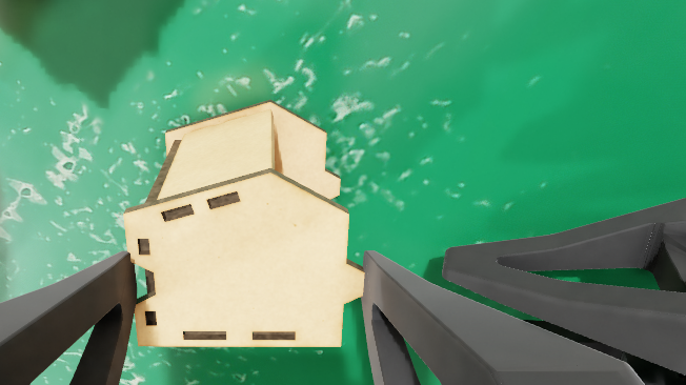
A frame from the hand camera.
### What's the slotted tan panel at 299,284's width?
around 5.4 centimeters

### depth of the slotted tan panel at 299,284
around 14.3 centimeters

